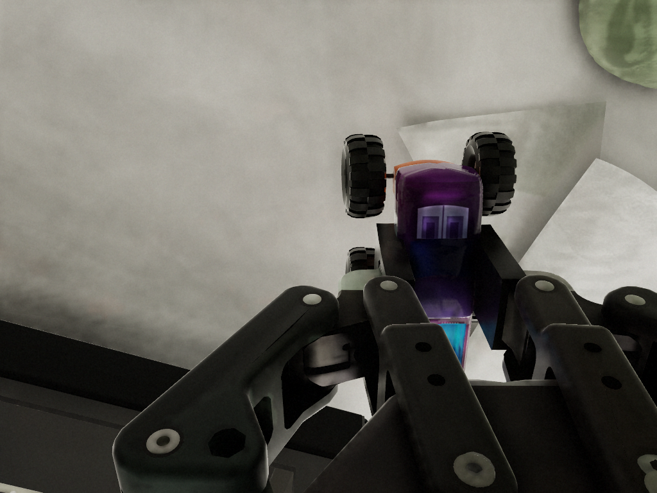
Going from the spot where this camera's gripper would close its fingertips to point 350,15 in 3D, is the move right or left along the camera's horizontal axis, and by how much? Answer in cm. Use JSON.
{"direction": "left", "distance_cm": 2.4}

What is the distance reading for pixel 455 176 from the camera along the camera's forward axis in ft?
0.500

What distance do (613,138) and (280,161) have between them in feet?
0.444

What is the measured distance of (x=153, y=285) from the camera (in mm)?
248

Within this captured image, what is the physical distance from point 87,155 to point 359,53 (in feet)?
0.385

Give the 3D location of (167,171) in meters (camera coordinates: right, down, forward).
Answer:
(-0.067, -0.031, 0.223)

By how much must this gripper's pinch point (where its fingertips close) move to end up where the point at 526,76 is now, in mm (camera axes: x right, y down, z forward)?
(43, -66, 34)

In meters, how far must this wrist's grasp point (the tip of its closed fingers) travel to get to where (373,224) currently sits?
0.064

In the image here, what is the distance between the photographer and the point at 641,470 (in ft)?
0.240

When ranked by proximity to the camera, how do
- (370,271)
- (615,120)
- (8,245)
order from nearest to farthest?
(370,271) → (615,120) → (8,245)

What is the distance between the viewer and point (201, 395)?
9.2cm

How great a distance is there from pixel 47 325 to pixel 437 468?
238mm

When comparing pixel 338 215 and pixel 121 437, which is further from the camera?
pixel 338 215

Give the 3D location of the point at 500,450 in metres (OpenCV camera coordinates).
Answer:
(0.025, 0.029, 0.077)

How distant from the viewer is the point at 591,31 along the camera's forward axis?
0.185 meters

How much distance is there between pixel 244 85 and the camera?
0.207m

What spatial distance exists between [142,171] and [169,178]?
0.037 ft

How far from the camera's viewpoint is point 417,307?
0.384ft

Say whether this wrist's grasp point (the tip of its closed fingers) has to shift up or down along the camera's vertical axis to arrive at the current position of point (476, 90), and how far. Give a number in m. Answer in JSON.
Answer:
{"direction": "up", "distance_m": 0.062}

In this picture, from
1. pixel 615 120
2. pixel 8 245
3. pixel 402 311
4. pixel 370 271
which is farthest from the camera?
pixel 8 245

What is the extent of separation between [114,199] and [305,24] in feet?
0.353

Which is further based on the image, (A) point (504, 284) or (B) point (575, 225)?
(B) point (575, 225)

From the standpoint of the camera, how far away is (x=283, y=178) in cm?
22.4

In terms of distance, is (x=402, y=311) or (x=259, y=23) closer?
(x=402, y=311)

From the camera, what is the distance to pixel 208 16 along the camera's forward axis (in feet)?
0.644

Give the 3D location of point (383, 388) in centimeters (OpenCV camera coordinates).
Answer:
(1.1, 2.8, 10.6)

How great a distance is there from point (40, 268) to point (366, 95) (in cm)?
16.5
